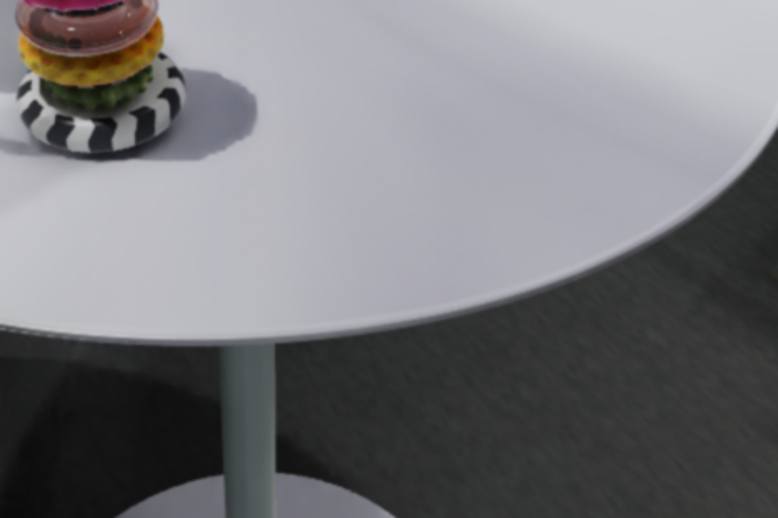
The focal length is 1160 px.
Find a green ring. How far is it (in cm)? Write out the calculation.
Pixel: (92, 94)
Opposite edges: (53, 98), (149, 82)
Size in the image = sqrt((149 - 53)^2 + (98 - 82)^2) = 97 px
True size: about 5.9 cm
Depth = focal length * true size / size in the image = 1160 * 5.9 / 97 = 70.6 cm
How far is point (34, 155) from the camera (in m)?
0.714
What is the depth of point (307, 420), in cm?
191.9
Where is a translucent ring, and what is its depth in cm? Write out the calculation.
Pixel: (49, 34)
Opposite edges: (20, 32), (156, 16)
Size in the image = sqrt((156 - 20)^2 + (32 - 16)^2) = 137 px
True size: about 7.9 cm
Depth = focal length * true size / size in the image = 1160 * 7.9 / 137 = 66.9 cm
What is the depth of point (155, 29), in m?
0.724
